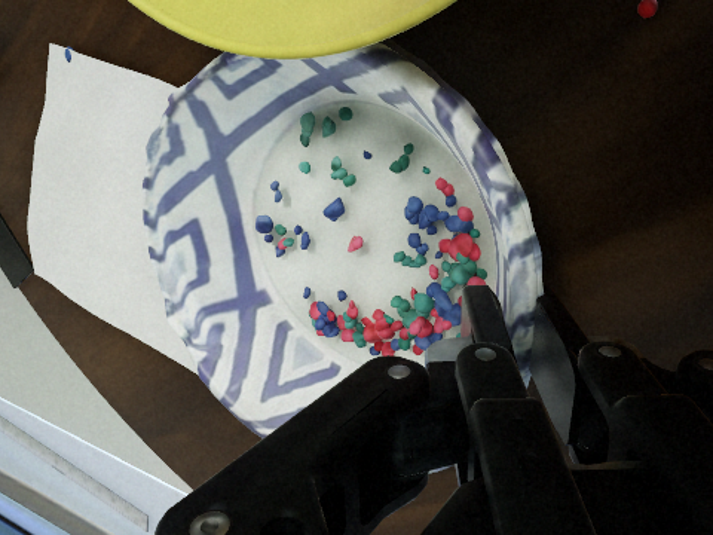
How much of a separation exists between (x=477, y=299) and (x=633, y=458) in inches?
2.47

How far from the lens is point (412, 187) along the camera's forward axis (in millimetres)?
206

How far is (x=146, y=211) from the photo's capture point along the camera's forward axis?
22.8 cm

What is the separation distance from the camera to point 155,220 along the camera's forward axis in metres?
0.23

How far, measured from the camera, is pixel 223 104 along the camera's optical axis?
20.7 centimetres

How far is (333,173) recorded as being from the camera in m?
0.22

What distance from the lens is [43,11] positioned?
280mm

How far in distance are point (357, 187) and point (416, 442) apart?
118mm

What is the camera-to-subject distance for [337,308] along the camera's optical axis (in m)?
0.24

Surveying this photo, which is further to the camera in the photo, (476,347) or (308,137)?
(308,137)

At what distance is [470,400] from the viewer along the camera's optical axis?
0.361 ft

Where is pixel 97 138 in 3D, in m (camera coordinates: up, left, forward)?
(0.057, 0.115, 0.282)

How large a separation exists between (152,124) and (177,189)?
0.167 feet

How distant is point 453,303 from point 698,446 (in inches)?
4.98

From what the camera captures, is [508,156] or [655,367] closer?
[655,367]

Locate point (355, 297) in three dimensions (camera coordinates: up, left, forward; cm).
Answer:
(-1.2, 0.0, 23.6)

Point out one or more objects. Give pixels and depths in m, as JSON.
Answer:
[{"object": "ruler", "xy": [101, 494], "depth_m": 0.794}, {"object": "gravel", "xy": [323, 311], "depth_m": 0.239}]

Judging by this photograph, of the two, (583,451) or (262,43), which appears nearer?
(583,451)
